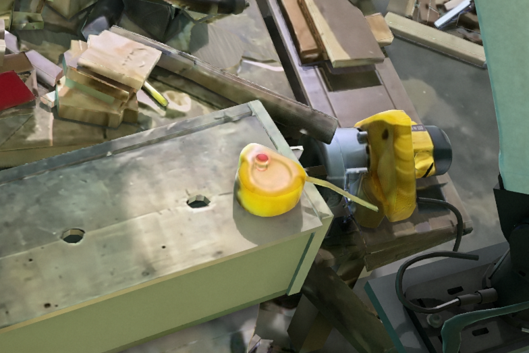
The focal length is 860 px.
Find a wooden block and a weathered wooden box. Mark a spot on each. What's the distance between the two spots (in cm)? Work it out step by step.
Wooden block: at (90, 104), depth ≈ 95.7 cm
Weathered wooden box: at (19, 287), depth ≈ 69.5 cm
Gap in the image plane ≈ 17.7 cm
Depth gap = 95.7 - 69.5 = 26.2 cm
Distance = sqrt(gap in the image plane^2 + depth gap^2) = sqrt(17.7^2 + 26.2^2) = 31.6 cm
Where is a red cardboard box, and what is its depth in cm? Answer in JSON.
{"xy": [5, 88], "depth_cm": 92.7}
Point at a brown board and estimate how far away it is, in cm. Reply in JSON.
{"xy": [345, 42], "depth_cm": 149.3}
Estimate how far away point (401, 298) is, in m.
0.69
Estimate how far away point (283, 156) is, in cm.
77.1
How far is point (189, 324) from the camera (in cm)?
84.3
